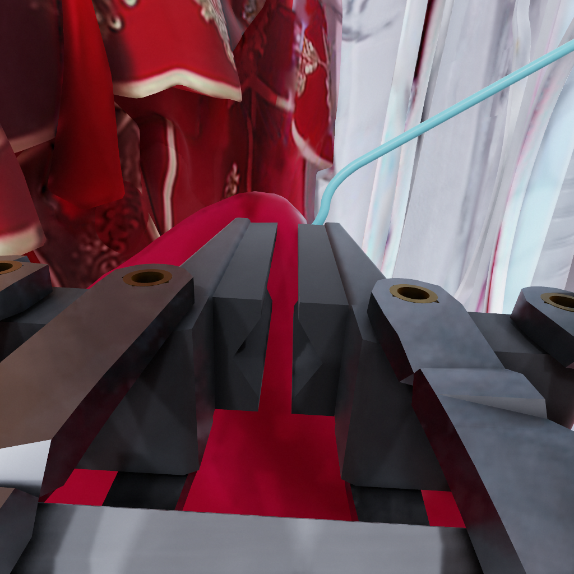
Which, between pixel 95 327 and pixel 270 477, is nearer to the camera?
pixel 95 327

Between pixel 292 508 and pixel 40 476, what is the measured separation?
94mm

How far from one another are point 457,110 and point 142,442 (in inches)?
4.58

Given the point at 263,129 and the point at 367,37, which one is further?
the point at 367,37

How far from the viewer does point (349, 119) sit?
16.82 inches

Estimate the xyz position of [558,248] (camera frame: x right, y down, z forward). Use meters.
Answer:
(0.296, -0.042, 0.403)

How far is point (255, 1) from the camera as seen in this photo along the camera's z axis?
28.1 centimetres

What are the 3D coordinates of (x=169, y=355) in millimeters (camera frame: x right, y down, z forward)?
(-14, 8, 45)

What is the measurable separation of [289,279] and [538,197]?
0.182m

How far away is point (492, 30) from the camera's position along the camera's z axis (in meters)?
0.328

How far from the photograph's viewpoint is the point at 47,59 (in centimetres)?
17.6

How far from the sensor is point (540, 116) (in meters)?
0.183

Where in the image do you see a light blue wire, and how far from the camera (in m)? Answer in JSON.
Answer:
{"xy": [545, 58], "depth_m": 0.105}

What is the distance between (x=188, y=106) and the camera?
279 millimetres

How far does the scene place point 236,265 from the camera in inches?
2.76

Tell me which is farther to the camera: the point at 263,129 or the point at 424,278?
the point at 424,278

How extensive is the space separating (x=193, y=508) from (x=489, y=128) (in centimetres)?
38.7

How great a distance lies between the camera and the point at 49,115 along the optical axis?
18.2 cm
